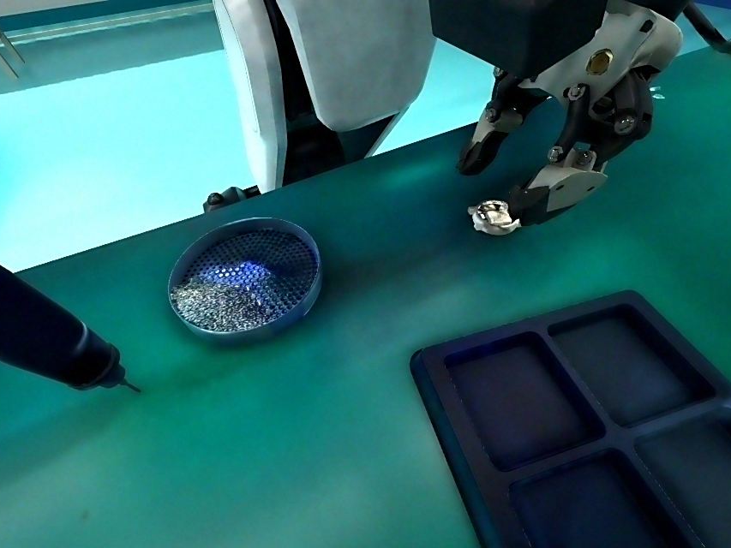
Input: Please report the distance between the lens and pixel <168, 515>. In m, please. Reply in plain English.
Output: That's 0.160m.
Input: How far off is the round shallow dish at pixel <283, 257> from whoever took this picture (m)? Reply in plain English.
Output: Roughly 0.259m.
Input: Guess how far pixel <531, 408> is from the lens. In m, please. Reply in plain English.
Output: Pixel <531, 408> sits about 0.187m away.
